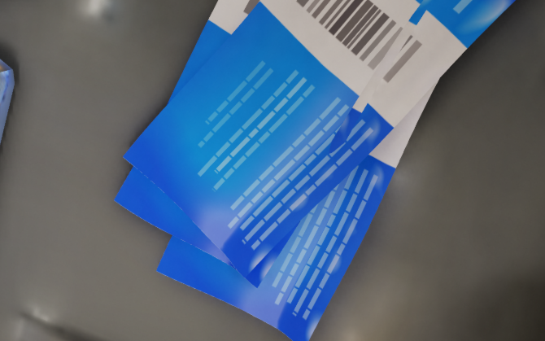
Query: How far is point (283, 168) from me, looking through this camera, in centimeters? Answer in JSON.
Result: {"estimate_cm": 27.4}
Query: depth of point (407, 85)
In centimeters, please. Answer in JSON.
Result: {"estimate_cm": 26.0}
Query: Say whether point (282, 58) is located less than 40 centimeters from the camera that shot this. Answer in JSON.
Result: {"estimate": true}
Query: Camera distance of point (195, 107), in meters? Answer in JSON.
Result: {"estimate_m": 0.274}
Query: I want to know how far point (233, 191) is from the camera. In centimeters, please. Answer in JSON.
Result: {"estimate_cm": 27.8}
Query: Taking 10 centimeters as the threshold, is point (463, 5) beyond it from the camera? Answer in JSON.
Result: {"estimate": true}
